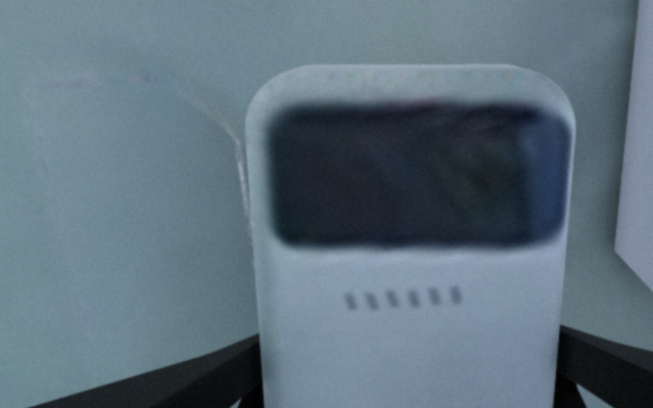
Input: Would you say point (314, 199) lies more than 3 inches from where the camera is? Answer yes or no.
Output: yes
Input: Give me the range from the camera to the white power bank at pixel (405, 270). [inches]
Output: 4.7 inches
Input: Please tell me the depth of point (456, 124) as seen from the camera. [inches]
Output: 4.2 inches
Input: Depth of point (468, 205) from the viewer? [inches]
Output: 4.4 inches
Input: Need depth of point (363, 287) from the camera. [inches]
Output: 4.8 inches
